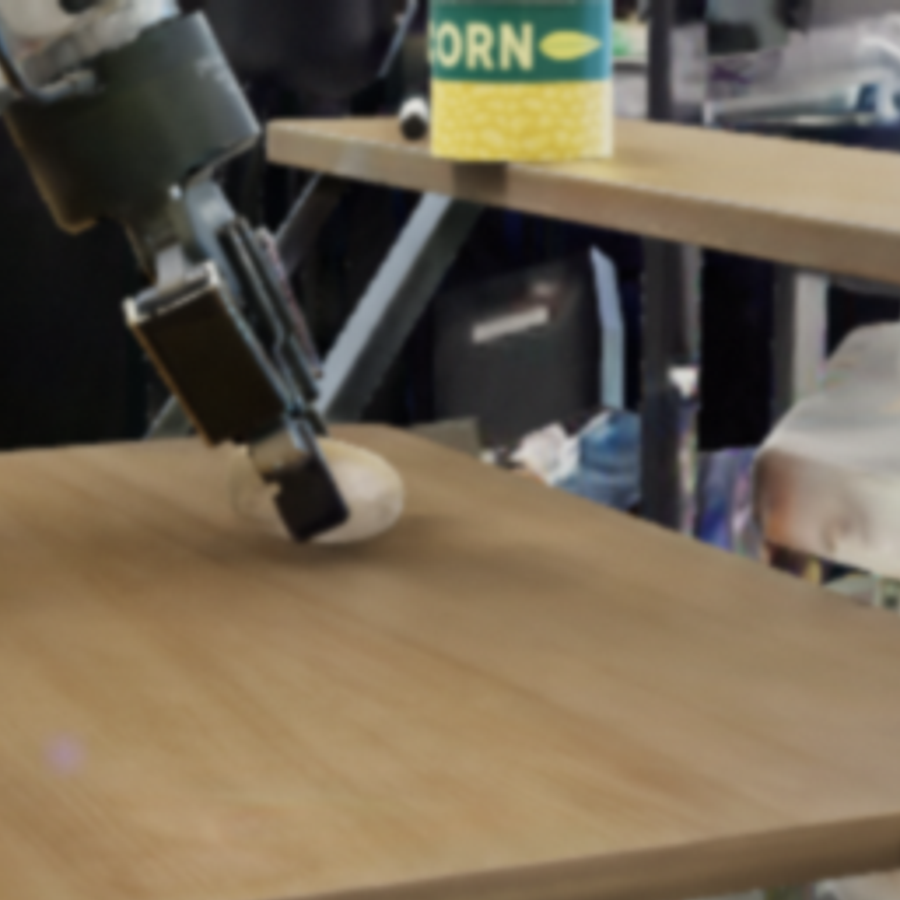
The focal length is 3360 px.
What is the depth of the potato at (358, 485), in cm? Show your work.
Physical size ≈ 3.1 cm
Endpoints: (358, 448), (358, 538)
Apparent size = 538 - 448 = 90 px
Depth = focal length · physical size / apparent size = 3360 · 3.1 / 90 = 115.7 cm
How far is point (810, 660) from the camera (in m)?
0.986
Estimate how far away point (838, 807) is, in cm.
83.0
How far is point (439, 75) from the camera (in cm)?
116.4
